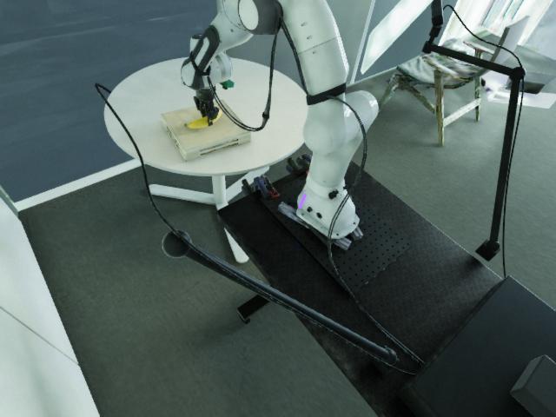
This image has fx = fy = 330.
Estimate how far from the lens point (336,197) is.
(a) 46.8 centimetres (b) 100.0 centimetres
(b) 100.0 centimetres
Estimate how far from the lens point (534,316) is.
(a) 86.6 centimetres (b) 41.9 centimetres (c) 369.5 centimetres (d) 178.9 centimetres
(a) 86.6 centimetres
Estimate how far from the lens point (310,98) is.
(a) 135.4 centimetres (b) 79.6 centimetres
(b) 79.6 centimetres
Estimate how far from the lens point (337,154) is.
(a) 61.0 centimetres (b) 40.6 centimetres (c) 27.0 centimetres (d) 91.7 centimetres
(d) 91.7 centimetres
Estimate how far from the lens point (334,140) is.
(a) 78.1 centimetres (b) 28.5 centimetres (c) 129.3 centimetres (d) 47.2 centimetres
(a) 78.1 centimetres
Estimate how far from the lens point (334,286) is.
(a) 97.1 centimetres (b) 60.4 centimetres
(a) 97.1 centimetres
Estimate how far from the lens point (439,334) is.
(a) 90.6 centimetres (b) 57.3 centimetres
(a) 90.6 centimetres
